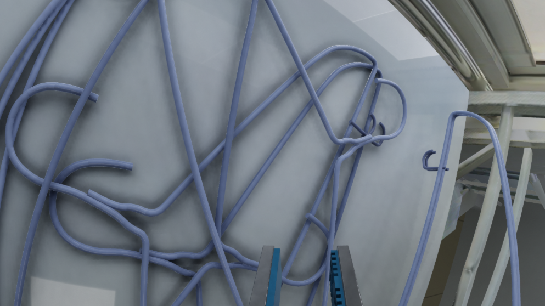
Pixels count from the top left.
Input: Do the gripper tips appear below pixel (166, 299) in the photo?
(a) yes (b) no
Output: (b) no
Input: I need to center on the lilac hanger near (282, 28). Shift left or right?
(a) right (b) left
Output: (b) left
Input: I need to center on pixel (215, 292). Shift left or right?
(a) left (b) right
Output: (a) left
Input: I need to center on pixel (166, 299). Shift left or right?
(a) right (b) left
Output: (b) left
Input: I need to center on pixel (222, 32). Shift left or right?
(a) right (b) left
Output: (b) left
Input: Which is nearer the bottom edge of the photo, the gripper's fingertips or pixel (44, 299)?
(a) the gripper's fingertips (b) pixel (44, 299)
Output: (b) pixel (44, 299)
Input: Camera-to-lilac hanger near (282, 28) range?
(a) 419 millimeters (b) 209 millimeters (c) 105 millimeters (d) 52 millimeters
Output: (b) 209 millimeters
